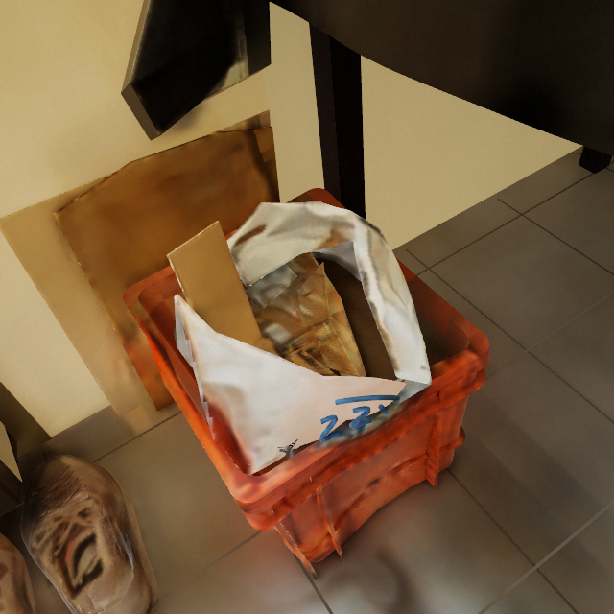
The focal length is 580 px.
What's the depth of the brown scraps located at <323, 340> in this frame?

66.1 cm

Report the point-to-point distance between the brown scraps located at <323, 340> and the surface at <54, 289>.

38.2 cm

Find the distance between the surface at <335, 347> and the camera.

65.1 cm

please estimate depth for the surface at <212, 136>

76.7 cm

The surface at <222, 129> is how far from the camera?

77.4 cm

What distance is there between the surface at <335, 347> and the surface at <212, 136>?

33.6 cm

